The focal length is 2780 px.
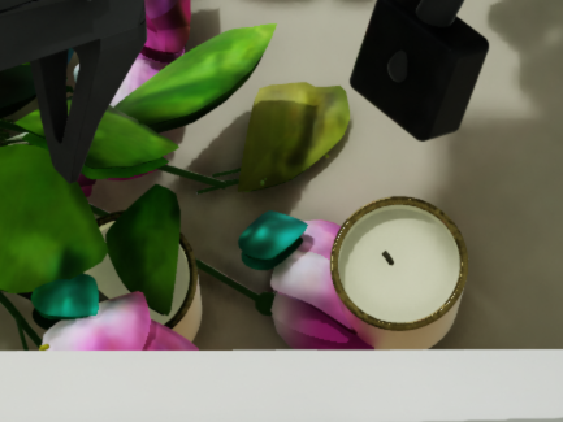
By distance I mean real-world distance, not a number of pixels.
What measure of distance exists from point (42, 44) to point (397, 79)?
0.499 feet

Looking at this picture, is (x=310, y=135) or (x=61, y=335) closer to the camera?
(x=61, y=335)

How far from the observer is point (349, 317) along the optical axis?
42.00 inches

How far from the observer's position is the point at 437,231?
1.059 m

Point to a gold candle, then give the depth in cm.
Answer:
[418,272], 105.6 cm

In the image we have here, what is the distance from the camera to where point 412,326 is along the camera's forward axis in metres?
1.042

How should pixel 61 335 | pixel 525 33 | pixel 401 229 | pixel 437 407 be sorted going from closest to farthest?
pixel 437 407 < pixel 61 335 < pixel 401 229 < pixel 525 33

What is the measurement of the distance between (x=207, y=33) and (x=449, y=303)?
0.173m

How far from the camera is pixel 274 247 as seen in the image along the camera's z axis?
3.537 ft

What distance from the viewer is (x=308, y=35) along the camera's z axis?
1139mm

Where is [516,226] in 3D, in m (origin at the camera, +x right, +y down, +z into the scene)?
(0.094, 0.006, 1.115)

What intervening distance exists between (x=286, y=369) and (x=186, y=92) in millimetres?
184

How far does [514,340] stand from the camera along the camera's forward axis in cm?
110.4

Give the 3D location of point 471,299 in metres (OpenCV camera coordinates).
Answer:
(0.076, 0.035, 1.108)

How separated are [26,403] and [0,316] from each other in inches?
8.03

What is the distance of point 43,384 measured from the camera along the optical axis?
0.917m

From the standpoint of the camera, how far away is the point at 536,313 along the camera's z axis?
1.106 metres

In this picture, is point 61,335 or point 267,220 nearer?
point 61,335
